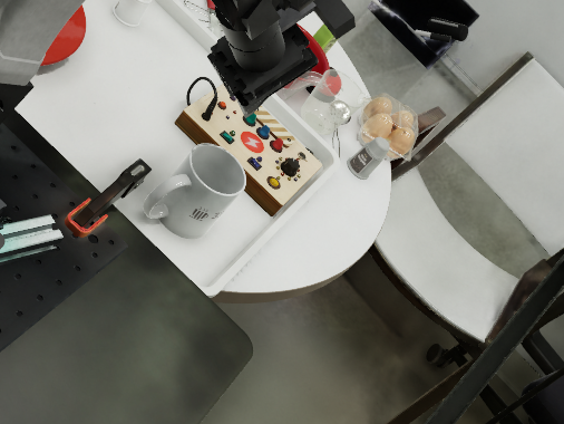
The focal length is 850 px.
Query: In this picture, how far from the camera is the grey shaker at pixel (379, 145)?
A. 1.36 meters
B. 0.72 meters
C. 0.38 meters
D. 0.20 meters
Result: A
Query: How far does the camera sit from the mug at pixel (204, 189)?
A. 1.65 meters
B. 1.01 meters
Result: B
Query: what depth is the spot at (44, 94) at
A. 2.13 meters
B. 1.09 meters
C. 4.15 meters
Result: B
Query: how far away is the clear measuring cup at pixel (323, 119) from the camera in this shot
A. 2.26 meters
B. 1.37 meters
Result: B
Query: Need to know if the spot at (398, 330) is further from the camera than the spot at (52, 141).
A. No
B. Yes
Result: B
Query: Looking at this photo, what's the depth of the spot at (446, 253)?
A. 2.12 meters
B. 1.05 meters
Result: A
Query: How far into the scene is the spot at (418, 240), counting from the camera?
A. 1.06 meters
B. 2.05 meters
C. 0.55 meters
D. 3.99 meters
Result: B
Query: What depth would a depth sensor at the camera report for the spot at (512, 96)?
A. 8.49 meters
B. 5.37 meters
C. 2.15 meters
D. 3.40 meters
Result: C
